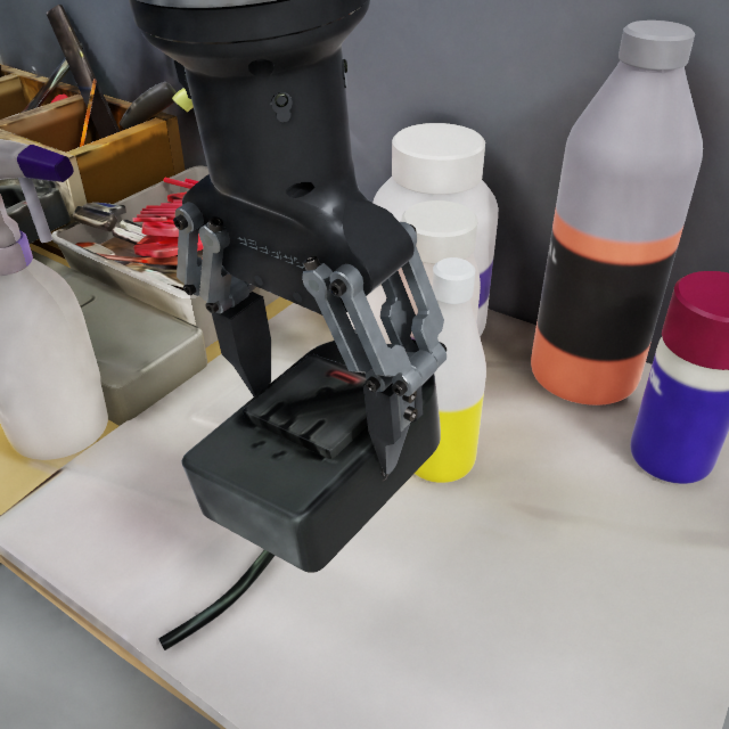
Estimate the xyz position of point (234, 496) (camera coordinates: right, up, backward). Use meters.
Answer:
(-0.054, -0.054, -0.314)

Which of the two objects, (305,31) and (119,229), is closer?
(305,31)

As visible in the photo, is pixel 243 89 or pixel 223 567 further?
pixel 223 567

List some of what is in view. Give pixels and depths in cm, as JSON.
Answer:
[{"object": "tall bottle", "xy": [632, 182], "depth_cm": 45.8}]

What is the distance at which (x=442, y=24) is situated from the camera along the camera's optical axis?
1.847 feet

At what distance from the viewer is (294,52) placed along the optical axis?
0.21m

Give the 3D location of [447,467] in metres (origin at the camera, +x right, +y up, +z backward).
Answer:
(0.054, -0.067, -0.494)

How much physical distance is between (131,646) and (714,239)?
45.9 cm

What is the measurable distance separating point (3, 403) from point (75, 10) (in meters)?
0.48

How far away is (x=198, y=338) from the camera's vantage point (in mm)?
590

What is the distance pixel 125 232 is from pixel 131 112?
5.83 inches

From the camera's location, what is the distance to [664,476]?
1.646 ft

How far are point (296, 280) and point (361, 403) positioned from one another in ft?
0.26

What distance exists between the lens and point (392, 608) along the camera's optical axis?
17.00 inches

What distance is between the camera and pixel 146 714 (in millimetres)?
690

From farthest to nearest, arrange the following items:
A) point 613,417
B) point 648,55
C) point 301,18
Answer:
1. point 613,417
2. point 648,55
3. point 301,18

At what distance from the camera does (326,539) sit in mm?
310

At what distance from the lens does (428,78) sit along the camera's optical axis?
23.30 inches
